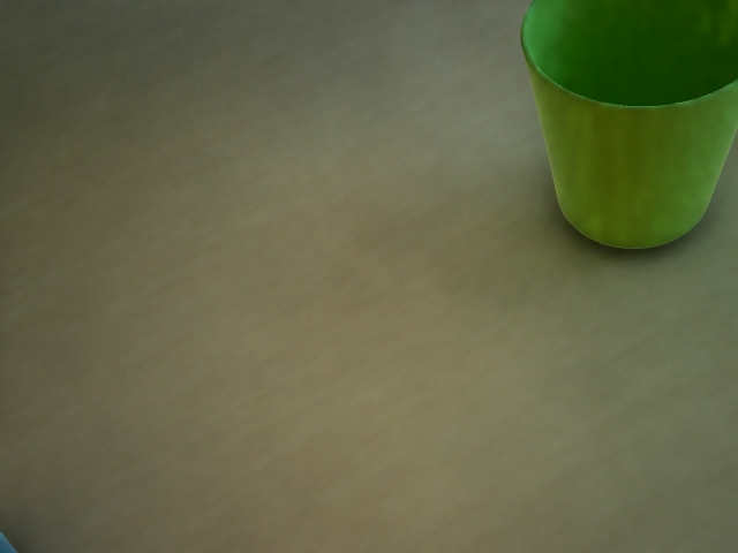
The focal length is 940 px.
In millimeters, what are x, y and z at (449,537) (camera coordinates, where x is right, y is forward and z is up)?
(25, 292, -81)

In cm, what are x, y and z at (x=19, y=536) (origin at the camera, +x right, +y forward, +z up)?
(-11.9, 31.8, -8.8)

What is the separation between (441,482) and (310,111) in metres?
0.191

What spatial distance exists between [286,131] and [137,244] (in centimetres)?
8.3

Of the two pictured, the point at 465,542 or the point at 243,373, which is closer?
the point at 465,542

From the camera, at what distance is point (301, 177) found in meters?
0.397

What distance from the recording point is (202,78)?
0.449 metres

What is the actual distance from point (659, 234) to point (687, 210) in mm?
13

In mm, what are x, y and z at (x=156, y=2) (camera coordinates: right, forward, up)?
(-112, 493, 144)

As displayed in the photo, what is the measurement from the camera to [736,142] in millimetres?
367

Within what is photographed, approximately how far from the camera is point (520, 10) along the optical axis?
0.438 metres

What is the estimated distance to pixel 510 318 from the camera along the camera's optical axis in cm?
33.7

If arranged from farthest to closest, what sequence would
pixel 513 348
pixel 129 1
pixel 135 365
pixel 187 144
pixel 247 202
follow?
pixel 129 1
pixel 187 144
pixel 247 202
pixel 135 365
pixel 513 348

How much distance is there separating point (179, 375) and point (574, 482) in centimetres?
14.7

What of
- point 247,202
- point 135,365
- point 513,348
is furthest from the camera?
point 247,202

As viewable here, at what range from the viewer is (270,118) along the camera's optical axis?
1.389 feet

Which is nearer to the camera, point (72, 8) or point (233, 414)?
point (233, 414)

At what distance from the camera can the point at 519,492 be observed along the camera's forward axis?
0.297 metres

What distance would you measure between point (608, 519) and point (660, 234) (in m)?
0.105

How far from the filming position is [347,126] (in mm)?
411

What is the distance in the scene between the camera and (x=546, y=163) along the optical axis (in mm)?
378

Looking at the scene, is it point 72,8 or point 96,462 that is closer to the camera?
point 96,462

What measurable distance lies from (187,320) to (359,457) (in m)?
0.093
